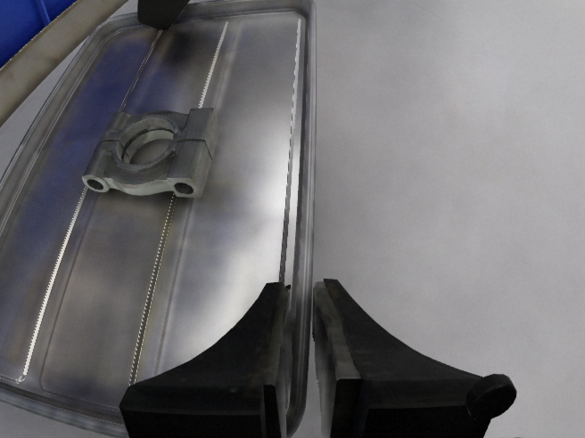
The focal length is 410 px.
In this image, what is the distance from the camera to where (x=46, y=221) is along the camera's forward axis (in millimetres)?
153

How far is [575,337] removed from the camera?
15.8cm

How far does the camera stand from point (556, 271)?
0.581 feet

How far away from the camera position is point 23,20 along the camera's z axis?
249mm

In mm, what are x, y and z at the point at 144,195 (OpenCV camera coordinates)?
(-59, -9, 156)

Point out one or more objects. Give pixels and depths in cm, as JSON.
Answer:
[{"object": "grey metal clamp block", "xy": [124, 141], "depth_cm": 15.9}]

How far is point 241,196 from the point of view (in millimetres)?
152

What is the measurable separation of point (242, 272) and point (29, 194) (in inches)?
4.42

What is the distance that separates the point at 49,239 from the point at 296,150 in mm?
109

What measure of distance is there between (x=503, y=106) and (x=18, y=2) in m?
0.364

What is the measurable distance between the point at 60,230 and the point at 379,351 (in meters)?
0.138

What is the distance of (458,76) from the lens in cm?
25.3

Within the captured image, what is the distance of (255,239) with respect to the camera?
0.463 ft

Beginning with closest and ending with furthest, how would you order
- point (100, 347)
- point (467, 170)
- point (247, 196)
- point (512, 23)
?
point (100, 347) < point (247, 196) < point (467, 170) < point (512, 23)

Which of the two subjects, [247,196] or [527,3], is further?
[527,3]

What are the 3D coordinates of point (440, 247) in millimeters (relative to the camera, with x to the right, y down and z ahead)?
(71, 15, 189)

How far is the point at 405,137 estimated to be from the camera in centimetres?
22.6

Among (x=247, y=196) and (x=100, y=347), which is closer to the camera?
(x=100, y=347)
